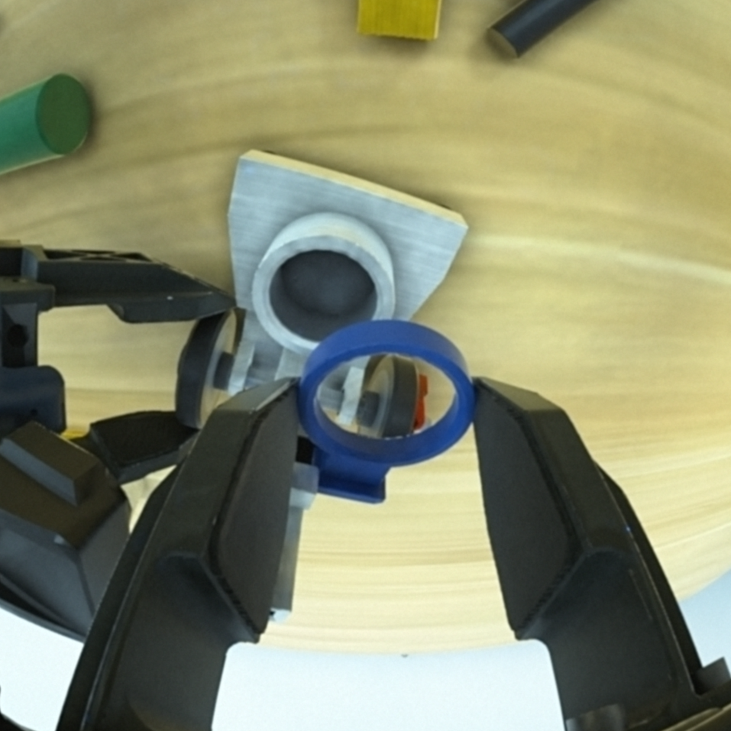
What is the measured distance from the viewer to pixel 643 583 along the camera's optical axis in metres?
0.030

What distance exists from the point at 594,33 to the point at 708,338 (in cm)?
16.5

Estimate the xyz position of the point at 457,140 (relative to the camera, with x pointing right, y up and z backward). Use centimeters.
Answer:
(3.0, 7.3, -11.2)

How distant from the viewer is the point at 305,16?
0.086 m

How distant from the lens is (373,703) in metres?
0.649

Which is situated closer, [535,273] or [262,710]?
[535,273]

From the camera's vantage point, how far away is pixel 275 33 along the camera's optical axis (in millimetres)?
89

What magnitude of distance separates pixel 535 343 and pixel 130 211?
7.03 inches

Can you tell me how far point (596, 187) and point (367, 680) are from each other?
96.9cm

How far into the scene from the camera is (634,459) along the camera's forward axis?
22.6 centimetres

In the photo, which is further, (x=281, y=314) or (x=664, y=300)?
(x=664, y=300)

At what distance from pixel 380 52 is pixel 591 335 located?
14.5 cm

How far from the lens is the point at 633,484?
0.249 meters

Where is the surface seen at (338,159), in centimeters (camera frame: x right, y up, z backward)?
(-0.9, 6.8, -11.8)

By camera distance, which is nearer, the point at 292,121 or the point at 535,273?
the point at 292,121

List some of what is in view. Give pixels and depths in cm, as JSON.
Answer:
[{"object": "cylinder", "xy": [55, 114], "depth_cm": 8.1}, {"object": "hoop", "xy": [357, 470], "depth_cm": 9.5}]

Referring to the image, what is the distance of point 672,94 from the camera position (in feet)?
0.289

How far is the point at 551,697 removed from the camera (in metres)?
0.612
